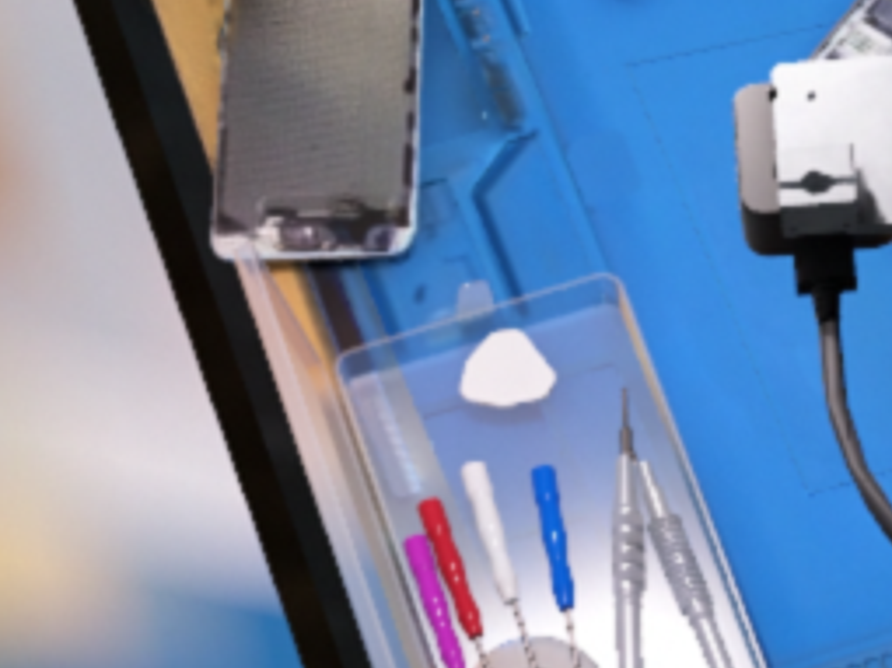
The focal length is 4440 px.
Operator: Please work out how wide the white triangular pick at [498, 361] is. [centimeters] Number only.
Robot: 3
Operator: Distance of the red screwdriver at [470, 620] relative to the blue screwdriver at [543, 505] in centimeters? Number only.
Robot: 5
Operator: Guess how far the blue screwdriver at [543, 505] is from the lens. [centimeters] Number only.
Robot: 149
